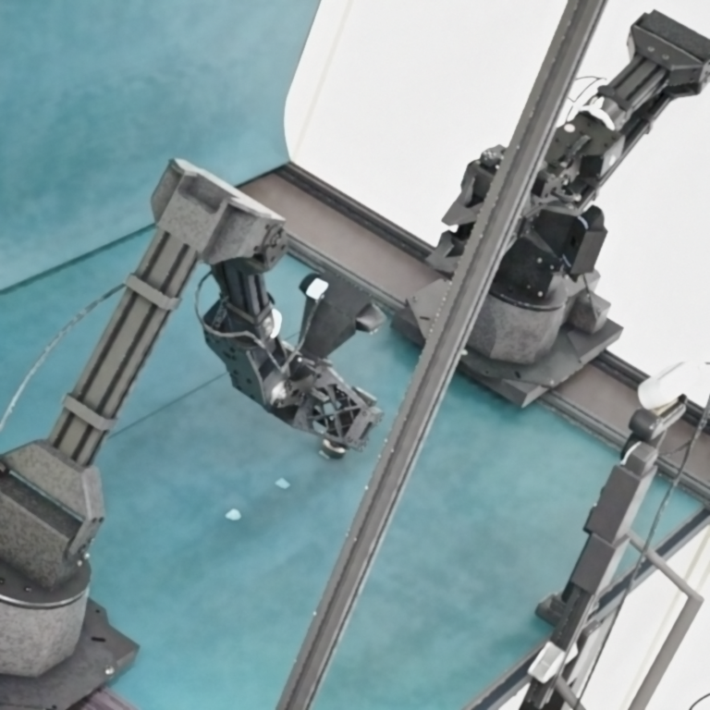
Give me the range from the camera to pixel (91, 340).
8.8 feet
Can you tell how far pixel (67, 239) is from the camera?
9.1 feet
Give me the range from the camera to pixel (114, 700).
7.2 feet
Estimate the real-world distance between pixel (114, 700) and pixel (221, 163).
3.3 feet
Quick one: depth of pixel (135, 277)?
6.8 feet
